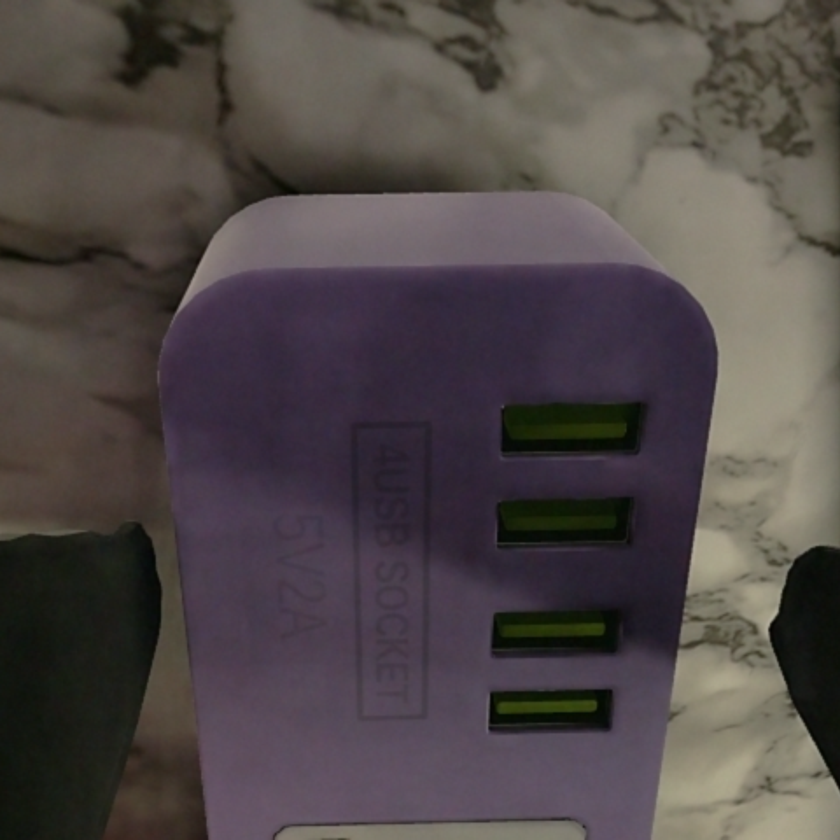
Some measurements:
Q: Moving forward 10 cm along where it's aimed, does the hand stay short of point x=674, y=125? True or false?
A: false
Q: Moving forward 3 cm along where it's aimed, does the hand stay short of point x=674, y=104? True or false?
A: true
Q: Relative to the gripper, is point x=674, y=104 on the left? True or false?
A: false
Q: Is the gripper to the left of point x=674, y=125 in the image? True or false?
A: true
